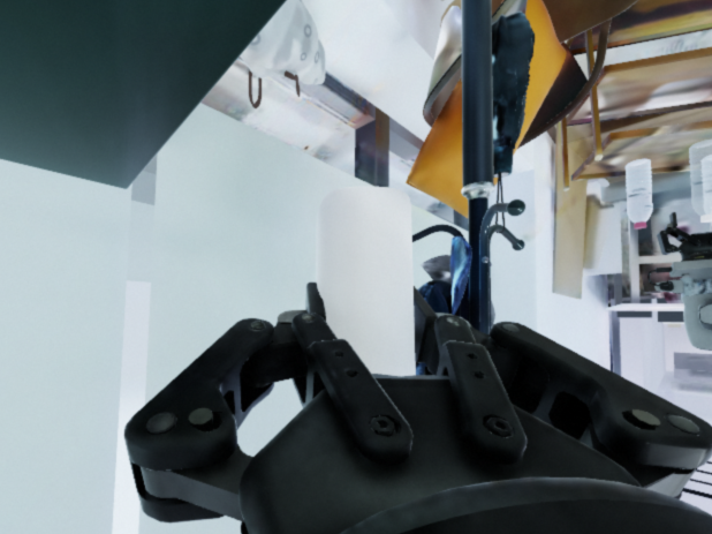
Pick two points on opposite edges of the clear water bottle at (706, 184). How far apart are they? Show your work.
Real span ~ 21.9 cm
Edge pixels: (704, 140), (708, 214)
Span in pixels = sqrt((708 - 704)**2 + (214 - 140)**2) = 74 px
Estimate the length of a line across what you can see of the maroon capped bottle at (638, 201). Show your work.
Real span ~ 22.9 cm
Edge pixels: (637, 159), (640, 228)
Span in pixels = sqrt((640 - 637)**2 + (228 - 159)**2) = 69 px
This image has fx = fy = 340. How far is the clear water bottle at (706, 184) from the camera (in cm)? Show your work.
Distance from the camera = focal length * real span / span in pixels = 340 * 21.9 / 74 = 100.6 cm
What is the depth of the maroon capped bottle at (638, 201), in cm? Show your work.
Distance from the camera = focal length * real span / span in pixels = 340 * 22.9 / 69 = 112.8 cm
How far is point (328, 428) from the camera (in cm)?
7.9
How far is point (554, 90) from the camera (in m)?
1.045
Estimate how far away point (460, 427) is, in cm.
8.1
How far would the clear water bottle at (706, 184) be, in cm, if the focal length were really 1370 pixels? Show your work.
Distance from the camera = focal length * real span / span in pixels = 1370 * 21.9 / 74 = 405.4 cm
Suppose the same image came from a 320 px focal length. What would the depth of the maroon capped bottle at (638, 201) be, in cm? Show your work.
Distance from the camera = focal length * real span / span in pixels = 320 * 22.9 / 69 = 106.2 cm
